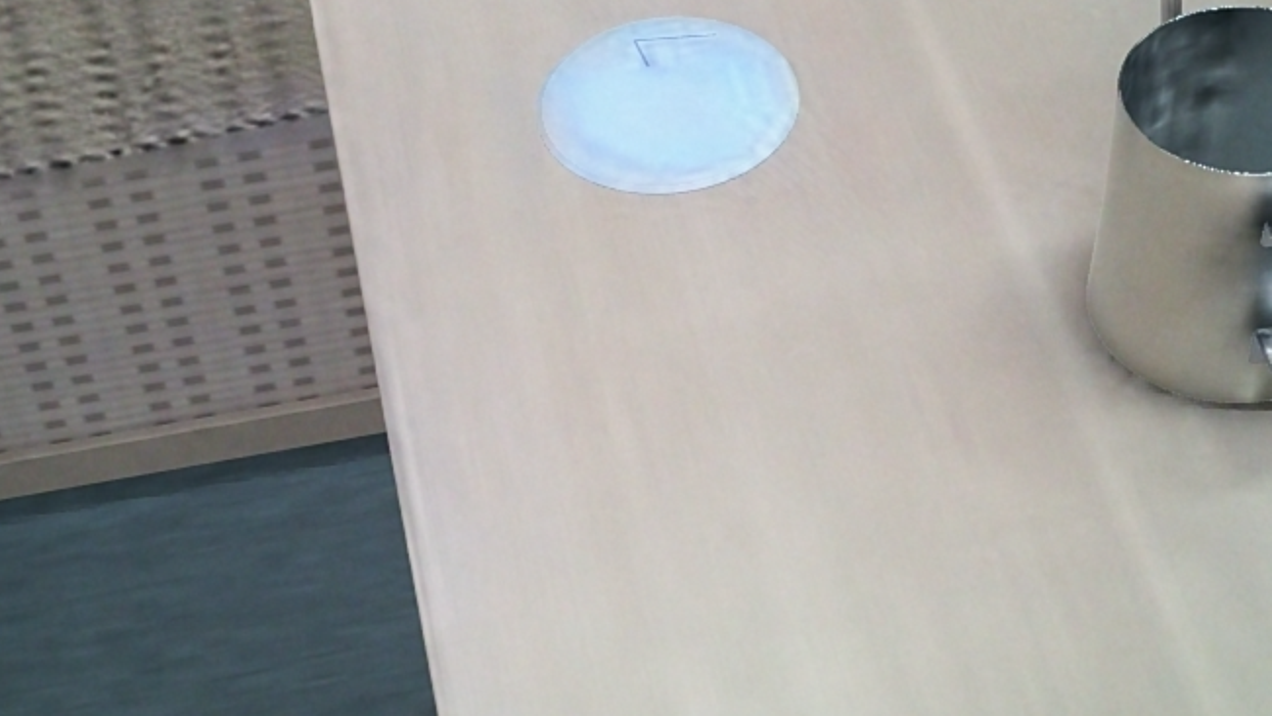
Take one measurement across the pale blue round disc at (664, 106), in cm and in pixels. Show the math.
Real size: about 7.8 cm
Endpoints: (536, 106), (797, 106)
Size in pixels = 797 - 536 = 261 px
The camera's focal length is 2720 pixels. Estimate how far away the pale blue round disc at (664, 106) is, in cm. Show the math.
Depth = focal length * real size / size in pixels = 2720 * 7.8 / 261 = 81.3 cm
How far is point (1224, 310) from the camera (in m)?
0.68
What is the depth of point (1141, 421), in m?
0.70
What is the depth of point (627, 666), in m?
0.67
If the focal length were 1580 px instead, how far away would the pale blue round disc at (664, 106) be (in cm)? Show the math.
Depth = focal length * real size / size in pixels = 1580 * 7.8 / 261 = 47.2 cm
